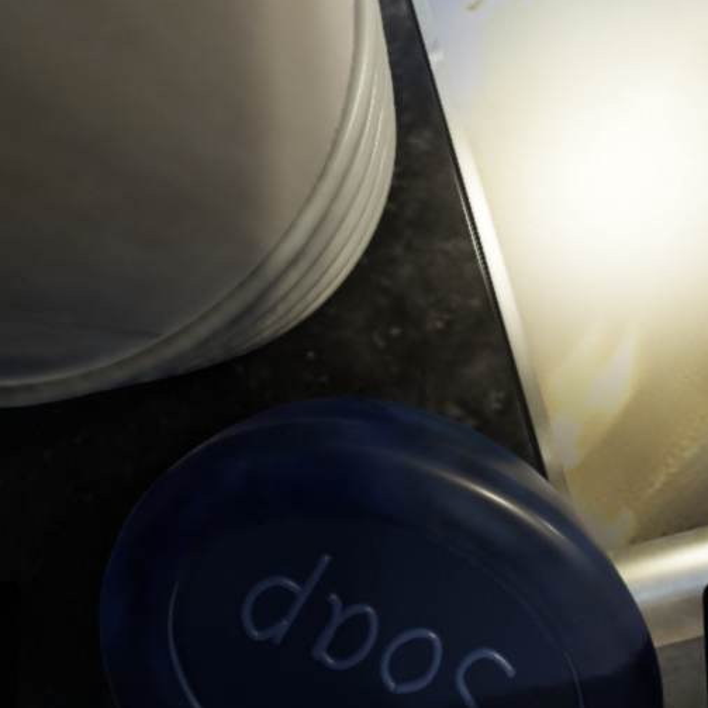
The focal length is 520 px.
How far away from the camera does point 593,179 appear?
225 mm

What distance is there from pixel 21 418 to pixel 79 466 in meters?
0.01

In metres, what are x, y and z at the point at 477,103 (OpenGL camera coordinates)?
(0.059, 0.118, -0.229)

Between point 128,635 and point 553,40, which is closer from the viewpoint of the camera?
point 128,635

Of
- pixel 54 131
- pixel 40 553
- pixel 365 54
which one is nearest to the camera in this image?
pixel 54 131

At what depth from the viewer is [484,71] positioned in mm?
228

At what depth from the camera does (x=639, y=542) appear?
231 mm

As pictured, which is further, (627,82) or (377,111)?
(627,82)

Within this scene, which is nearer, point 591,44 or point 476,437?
point 476,437

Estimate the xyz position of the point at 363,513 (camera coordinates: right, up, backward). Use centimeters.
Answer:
(0.2, -2.0, -7.0)

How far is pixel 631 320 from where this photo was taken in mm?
228

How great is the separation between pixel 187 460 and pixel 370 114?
51 mm

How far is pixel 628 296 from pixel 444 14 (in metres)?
0.16

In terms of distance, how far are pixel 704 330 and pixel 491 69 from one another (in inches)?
6.12

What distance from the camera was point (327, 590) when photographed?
73 mm

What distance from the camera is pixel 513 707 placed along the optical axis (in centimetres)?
7.0

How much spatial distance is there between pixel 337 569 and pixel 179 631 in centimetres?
2.1

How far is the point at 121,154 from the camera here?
33mm

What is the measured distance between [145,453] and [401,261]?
5.9 centimetres

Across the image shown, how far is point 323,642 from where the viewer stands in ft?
0.24

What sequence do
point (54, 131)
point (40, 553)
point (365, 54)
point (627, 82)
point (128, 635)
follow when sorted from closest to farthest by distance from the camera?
point (54, 131), point (365, 54), point (128, 635), point (40, 553), point (627, 82)

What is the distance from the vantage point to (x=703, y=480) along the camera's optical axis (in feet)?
0.74

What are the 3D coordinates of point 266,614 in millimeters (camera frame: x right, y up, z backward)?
(-11, -33, -74)
